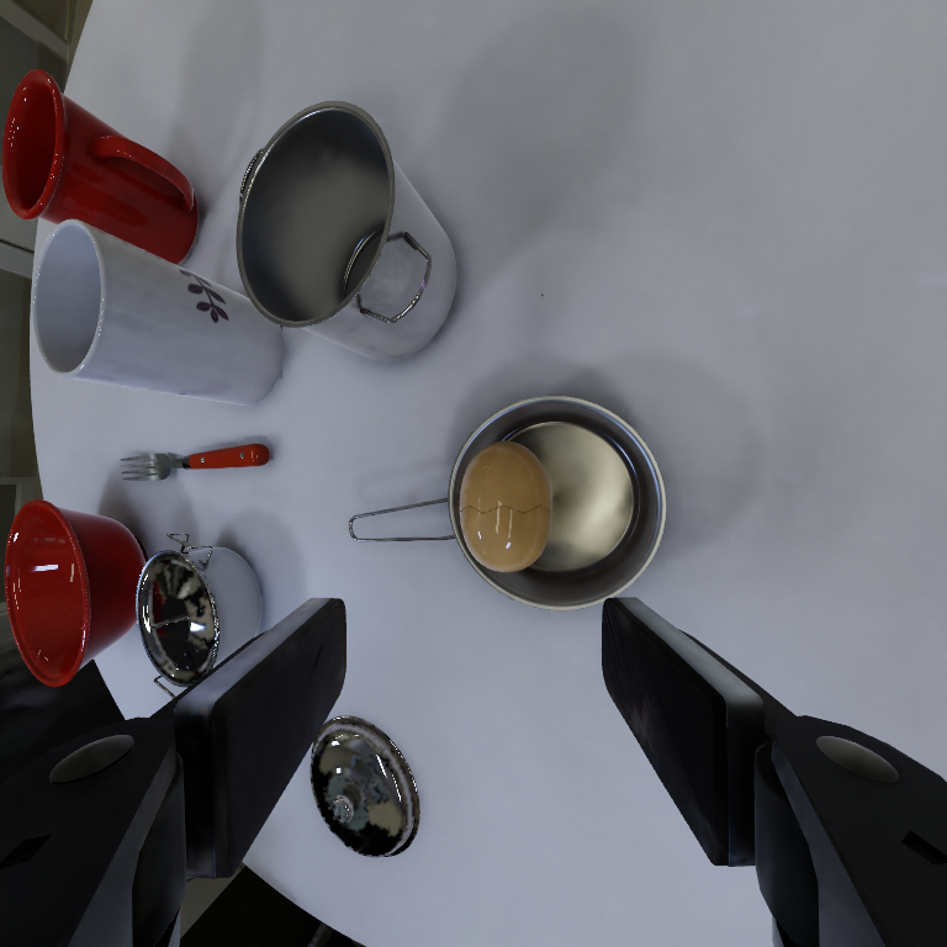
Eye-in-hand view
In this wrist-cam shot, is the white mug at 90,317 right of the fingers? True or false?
False.
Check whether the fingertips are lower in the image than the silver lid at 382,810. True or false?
False.
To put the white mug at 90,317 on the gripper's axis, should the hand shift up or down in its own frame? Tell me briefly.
Move the gripper up.
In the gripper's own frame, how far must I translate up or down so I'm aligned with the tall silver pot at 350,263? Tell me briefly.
Shift 17.6cm up.
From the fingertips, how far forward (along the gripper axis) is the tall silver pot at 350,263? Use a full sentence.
Moving straight along its axis, the tool tip reaches the level of the tall silver pot at 350,263 after 14.4cm.
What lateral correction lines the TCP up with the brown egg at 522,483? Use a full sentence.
Taken left-right from the claw, the brown egg at 522,483 is located 2.1cm to the right.
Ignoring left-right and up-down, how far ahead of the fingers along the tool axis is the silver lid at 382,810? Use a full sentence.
Ignoring sideways offset, the silver lid at 382,810 is ahead of the fingertips along the approach axis by 12.8cm.
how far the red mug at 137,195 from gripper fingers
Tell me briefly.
The red mug at 137,195 lies roughly 38.5cm from the fingertips.
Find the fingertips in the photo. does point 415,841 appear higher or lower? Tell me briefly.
Point 415,841 is lower in the photo.
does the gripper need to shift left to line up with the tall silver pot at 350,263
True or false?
True.
